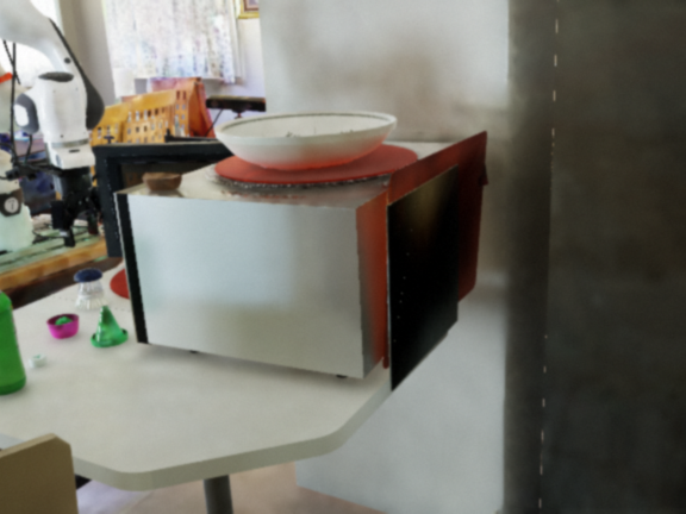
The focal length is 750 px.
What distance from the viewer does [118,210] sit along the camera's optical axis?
1287mm

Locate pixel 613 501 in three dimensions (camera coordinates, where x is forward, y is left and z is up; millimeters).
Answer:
(1663, -597, -540)

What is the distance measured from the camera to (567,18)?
4.640 ft

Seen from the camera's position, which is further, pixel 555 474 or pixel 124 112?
pixel 124 112

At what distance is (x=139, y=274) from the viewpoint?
4.287ft

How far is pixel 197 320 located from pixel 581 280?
2.592 ft

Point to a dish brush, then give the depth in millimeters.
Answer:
(88, 289), 1590 millimeters

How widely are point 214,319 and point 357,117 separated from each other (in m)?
0.505

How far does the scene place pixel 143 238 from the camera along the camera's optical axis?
1.278 m

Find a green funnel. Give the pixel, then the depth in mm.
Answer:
(118, 336), 1421 mm

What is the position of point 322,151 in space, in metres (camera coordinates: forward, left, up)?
(1.242, 0.035, 0.174)

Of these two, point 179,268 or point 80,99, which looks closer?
point 179,268

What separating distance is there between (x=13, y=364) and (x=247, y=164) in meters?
0.529

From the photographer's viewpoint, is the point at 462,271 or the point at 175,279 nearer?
the point at 175,279

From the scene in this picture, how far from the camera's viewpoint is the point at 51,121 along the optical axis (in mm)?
1465

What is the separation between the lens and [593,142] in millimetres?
1458

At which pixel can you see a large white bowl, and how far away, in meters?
(284, 150), 1.235 meters

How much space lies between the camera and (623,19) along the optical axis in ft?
4.490

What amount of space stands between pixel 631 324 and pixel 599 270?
126 mm

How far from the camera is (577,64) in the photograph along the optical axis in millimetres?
1431
